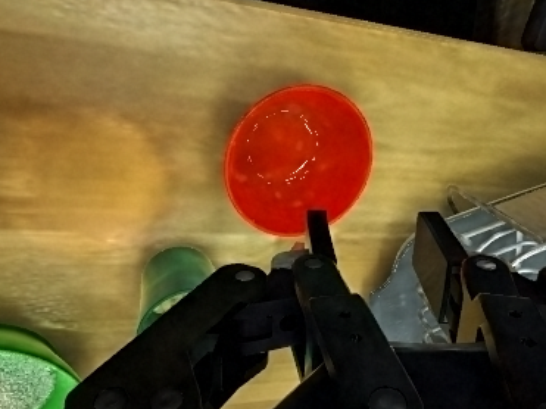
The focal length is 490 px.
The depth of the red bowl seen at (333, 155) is 0.386m.
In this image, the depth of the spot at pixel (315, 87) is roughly 0.324m.
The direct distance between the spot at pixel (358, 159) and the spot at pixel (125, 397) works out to 0.304m.
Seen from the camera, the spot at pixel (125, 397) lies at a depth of 0.084m.
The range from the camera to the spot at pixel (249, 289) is 0.116m.
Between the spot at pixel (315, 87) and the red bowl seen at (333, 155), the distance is 0.075m.
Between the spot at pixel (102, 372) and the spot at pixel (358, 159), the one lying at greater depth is the spot at pixel (358, 159).
